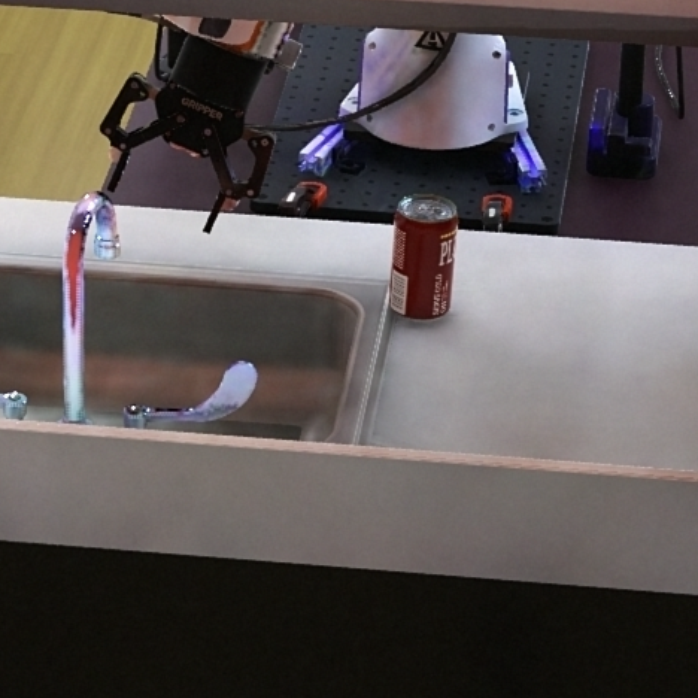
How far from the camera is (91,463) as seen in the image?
340.0 centimetres

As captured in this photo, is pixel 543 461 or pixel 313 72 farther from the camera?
pixel 313 72

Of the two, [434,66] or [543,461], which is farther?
[434,66]

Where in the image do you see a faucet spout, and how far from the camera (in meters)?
(96, 206), 3.452 meters

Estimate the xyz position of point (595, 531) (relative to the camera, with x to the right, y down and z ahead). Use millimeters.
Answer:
(199, 147, 3380)

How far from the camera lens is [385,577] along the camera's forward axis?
341.9cm

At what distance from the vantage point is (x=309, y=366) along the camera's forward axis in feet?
12.711

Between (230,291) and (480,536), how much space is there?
54.6 cm

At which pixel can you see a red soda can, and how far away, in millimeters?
[421, 296], 3774 millimeters

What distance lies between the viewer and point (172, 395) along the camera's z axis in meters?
3.882

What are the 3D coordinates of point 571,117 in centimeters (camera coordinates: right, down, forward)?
(22.7, -23.6, 427.8)

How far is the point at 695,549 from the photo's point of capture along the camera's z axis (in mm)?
3378

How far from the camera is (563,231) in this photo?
408.0cm

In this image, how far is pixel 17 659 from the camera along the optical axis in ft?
11.468

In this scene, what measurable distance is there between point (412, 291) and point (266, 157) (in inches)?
7.77

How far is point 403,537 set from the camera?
3.402m

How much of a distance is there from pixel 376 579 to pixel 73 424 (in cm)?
27.7

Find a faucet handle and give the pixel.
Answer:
(217, 407)

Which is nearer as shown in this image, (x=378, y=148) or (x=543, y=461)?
(x=543, y=461)

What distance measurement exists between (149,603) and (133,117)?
3.073 feet
